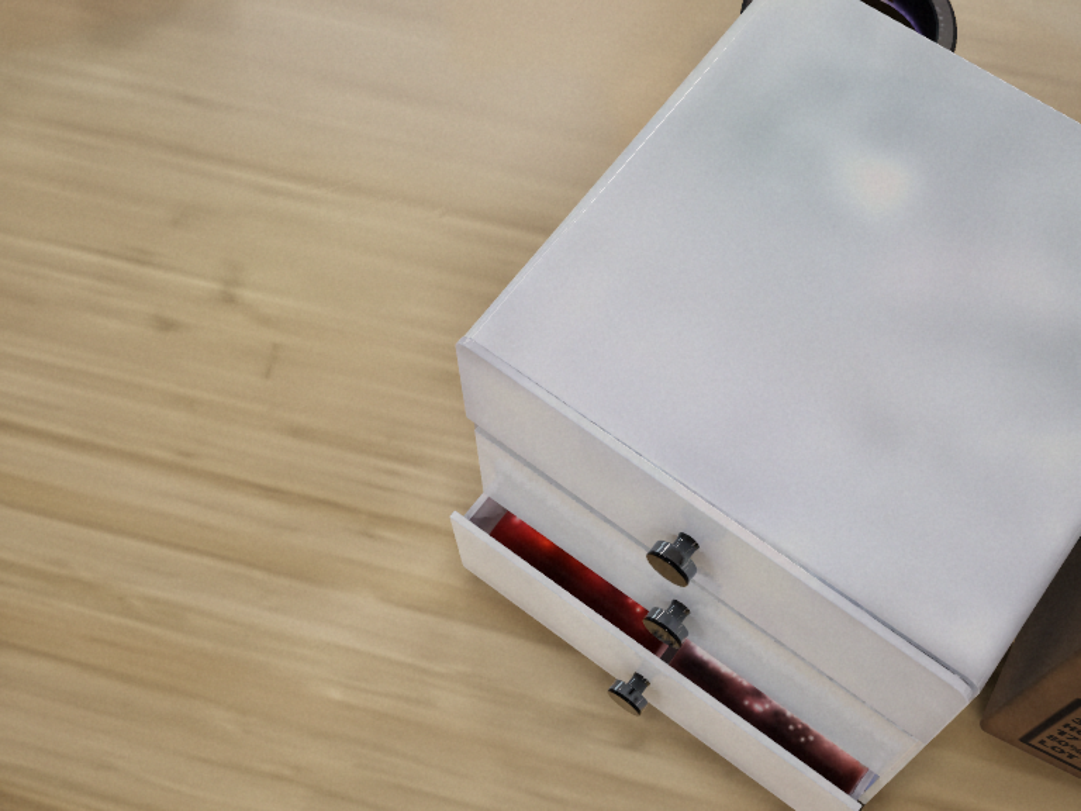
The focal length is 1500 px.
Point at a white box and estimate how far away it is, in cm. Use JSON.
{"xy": [783, 273], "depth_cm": 41.2}
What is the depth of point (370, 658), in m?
0.538
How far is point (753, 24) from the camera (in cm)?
44.7
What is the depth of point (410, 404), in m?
0.579
